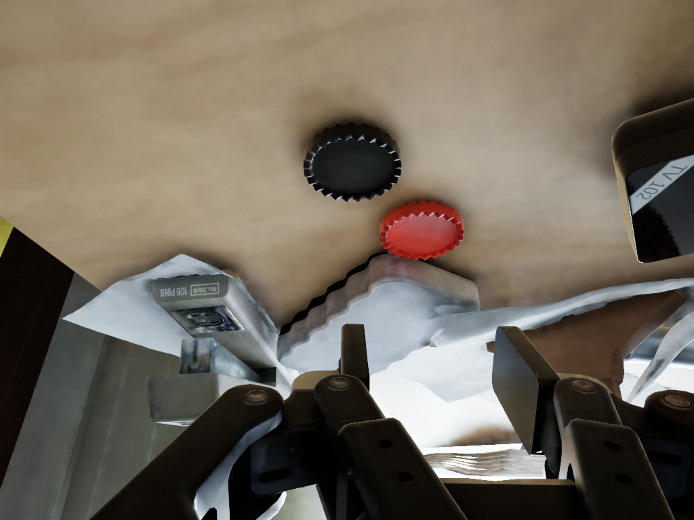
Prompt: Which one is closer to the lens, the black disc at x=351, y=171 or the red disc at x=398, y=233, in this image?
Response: the black disc

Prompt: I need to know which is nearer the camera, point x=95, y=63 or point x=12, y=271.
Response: point x=95, y=63

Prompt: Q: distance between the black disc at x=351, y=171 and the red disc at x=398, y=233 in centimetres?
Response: roughly 4.0 cm

